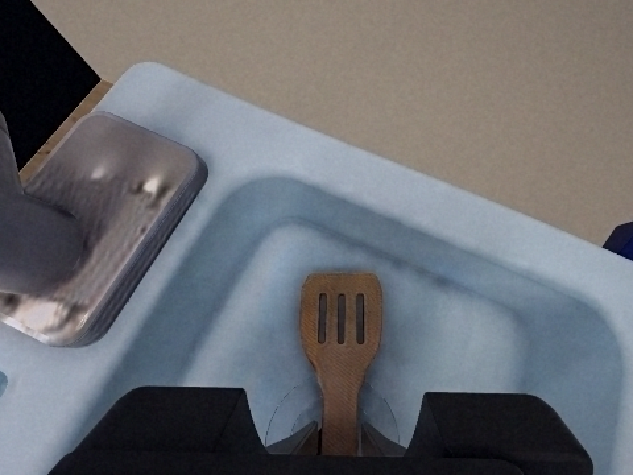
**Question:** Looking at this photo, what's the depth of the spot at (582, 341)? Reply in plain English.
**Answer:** Around 12.0 centimetres.

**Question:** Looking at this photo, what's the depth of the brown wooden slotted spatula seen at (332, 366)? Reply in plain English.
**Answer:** Around 14.8 centimetres.

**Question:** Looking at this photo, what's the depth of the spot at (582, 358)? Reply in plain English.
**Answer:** Around 11.9 centimetres.

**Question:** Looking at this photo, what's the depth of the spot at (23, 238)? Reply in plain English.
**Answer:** Around 9.1 centimetres.

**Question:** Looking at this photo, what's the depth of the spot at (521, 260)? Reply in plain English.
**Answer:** Around 11.2 centimetres.

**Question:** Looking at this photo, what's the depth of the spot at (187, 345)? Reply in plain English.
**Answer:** Around 15.3 centimetres.

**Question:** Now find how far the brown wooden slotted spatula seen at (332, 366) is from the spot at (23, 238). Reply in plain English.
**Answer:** Somewhere around 12.4 centimetres.

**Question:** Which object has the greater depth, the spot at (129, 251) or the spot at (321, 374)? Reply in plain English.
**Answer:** The spot at (321, 374), by depth.

